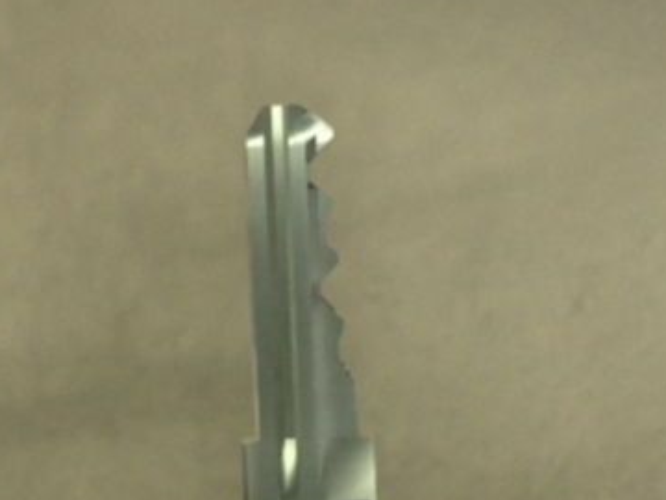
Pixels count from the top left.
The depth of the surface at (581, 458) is 5.5 inches.
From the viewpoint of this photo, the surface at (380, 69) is 4.9 inches away.
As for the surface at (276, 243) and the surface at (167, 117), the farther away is the surface at (167, 117).
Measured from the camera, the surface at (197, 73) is 4.9 inches away.
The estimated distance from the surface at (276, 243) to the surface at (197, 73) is 2.0 inches.
